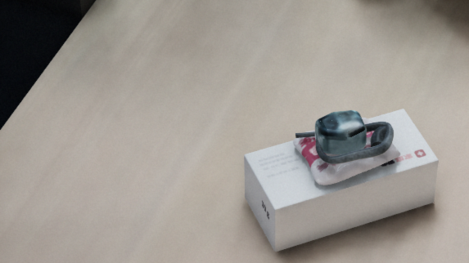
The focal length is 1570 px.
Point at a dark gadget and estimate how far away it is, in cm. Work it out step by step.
Position in the image: (349, 125)
Edge pixels: (315, 142), (392, 126)
Size in pixels = √((392 - 315)² + (142 - 126)²) = 79 px
Actual size ≈ 5.6 cm
Distance = focal length · actual size / size in pixels = 1570 · 5.6 / 79 = 111.3 cm
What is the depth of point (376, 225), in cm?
115.1
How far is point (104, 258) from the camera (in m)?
1.112
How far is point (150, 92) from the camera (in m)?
1.234
